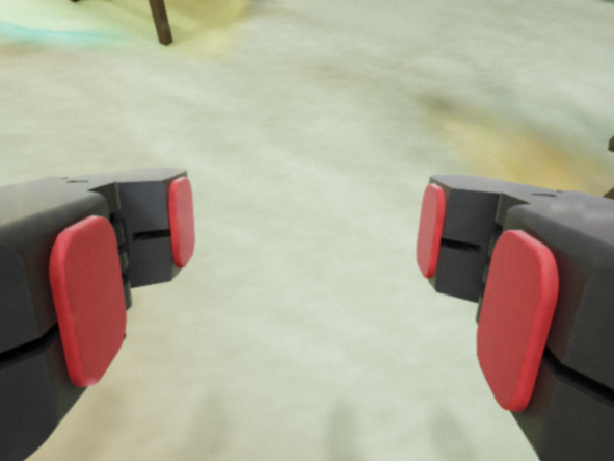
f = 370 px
the stool at pixel [155, 8] distance from viewpoint: 871 millimeters
distance camera to pixel [564, 437]: 61 millimeters
farther from lens, pixel [502, 198] or pixel [65, 405]: pixel [502, 198]
range to pixel [16, 369]: 58 millimeters
